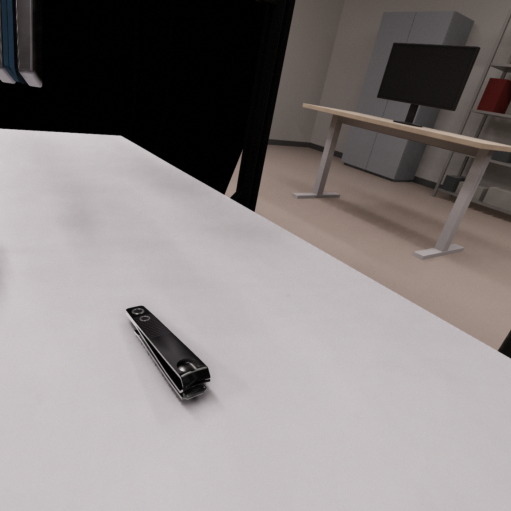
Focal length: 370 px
the metal nail clipper at (x=176, y=363) real width - 1.2 centimetres
the metal nail clipper at (x=176, y=363) distance from lens - 12.9 centimetres
